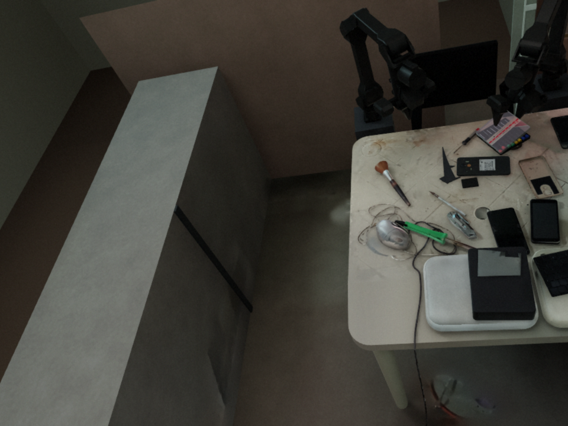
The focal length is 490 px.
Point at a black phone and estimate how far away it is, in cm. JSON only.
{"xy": [483, 163], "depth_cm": 154.0}
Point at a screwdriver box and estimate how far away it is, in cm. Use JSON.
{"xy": [487, 134], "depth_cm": 159.2}
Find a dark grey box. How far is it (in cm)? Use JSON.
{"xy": [496, 268], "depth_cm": 121.8}
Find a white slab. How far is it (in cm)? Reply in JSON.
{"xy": [444, 288], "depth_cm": 127.2}
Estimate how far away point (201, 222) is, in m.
1.865
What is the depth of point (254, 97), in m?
2.313
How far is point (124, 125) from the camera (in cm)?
207.3
